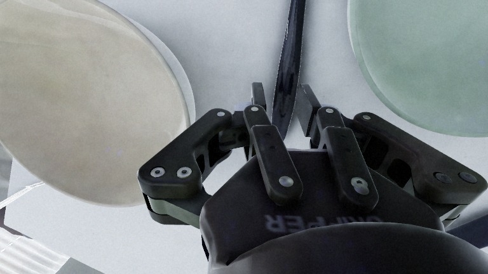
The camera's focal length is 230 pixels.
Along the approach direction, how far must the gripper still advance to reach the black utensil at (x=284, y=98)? 1.5 centimeters
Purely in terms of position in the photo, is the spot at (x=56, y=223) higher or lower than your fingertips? lower
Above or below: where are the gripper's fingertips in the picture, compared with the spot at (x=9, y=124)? above
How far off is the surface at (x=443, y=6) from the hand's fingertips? 12.8 centimeters
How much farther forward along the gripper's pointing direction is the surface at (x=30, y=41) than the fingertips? 1.6 centimeters
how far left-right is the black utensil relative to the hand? 0.8 centimeters to the right
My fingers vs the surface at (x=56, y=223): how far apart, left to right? 28.5 centimeters to the left
